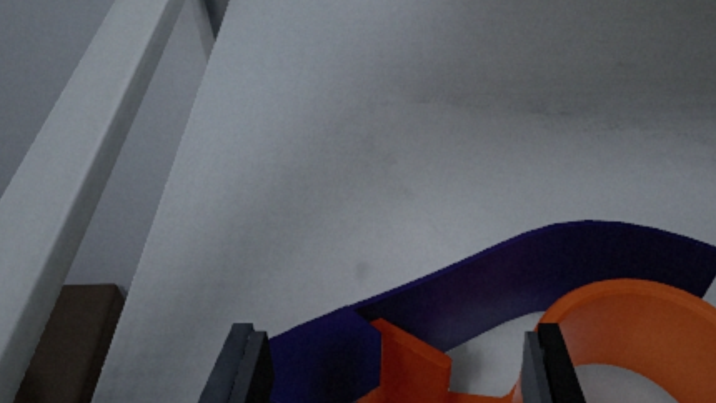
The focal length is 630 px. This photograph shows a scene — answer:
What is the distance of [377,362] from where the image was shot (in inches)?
6.89

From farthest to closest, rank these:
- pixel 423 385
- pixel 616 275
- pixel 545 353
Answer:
1. pixel 616 275
2. pixel 423 385
3. pixel 545 353

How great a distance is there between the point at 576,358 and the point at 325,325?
0.102 meters

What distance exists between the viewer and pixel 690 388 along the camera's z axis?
20.9 centimetres

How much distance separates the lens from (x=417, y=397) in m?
0.209

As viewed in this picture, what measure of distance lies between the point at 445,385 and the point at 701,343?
0.085 m

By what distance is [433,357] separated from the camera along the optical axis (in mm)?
186

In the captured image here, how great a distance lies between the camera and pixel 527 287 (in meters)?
0.226

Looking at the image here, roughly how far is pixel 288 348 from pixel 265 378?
0.164 ft

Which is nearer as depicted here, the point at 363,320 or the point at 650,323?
the point at 363,320

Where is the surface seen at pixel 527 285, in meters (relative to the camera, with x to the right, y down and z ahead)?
(0.062, 0.031, 0.225)

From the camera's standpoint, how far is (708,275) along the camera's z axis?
202 mm

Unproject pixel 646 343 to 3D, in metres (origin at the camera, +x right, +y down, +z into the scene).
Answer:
(0.102, 0.050, 0.212)

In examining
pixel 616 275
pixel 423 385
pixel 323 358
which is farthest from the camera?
pixel 616 275

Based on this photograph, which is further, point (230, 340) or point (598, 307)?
point (598, 307)

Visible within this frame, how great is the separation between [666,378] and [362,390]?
0.395 feet

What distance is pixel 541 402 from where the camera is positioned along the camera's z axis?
0.109 meters

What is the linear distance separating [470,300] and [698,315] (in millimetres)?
73

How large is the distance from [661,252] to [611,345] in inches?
1.55

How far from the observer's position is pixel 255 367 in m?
0.123

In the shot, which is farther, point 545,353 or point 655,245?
point 655,245

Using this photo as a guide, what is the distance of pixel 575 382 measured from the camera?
11.3 cm

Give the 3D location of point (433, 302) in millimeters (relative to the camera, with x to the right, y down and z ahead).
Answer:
(25, 33, 204)
